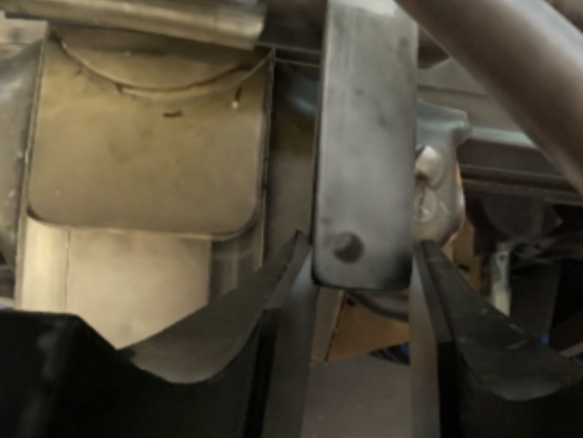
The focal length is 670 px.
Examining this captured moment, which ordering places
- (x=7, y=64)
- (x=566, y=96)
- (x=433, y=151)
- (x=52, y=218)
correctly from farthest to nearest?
(x=433, y=151) → (x=7, y=64) → (x=52, y=218) → (x=566, y=96)

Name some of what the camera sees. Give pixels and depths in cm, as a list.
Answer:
- flat steel bar (378,153): 14.0 cm

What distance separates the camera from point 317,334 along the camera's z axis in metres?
0.430

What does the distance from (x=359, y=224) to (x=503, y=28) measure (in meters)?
0.066

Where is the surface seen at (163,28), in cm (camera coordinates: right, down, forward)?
(-3.3, -4.8, 16.2)

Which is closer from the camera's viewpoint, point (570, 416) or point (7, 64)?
point (570, 416)

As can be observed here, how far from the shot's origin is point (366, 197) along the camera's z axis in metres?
0.138

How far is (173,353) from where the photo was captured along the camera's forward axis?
0.079 metres

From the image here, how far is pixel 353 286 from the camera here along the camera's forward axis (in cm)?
13.4

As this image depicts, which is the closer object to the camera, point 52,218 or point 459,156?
point 52,218

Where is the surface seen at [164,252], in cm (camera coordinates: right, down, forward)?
(-4.2, 1.1, 21.8)

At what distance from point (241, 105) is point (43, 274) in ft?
0.285

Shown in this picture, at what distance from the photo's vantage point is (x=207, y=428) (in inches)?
2.57

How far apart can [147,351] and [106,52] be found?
0.143 meters

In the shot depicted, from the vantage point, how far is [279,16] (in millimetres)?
181

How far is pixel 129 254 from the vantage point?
21.6 centimetres

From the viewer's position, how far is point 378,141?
0.140 m

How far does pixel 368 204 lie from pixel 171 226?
0.272 ft
